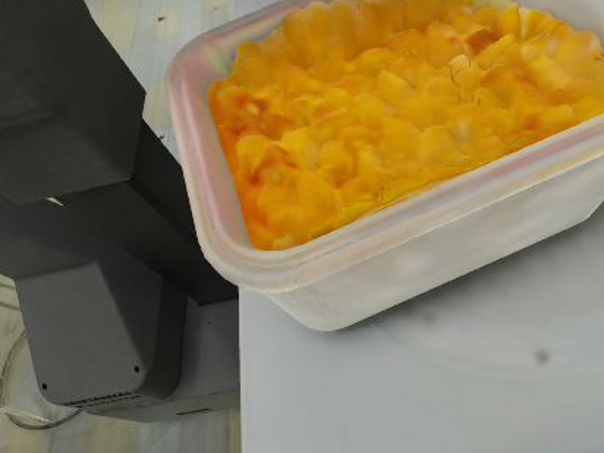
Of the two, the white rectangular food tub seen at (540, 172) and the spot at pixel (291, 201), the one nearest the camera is the white rectangular food tub seen at (540, 172).
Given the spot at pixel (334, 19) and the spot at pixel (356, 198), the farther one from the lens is the spot at pixel (334, 19).
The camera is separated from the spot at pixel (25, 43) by 38.4cm.
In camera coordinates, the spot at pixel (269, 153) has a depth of 18.4cm.
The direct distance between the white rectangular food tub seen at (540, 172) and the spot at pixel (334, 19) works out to 14.1cm.
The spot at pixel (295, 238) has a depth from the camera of 15.6cm.
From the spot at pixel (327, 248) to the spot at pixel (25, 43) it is 39.6cm.
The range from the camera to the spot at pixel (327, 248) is 14.0cm.
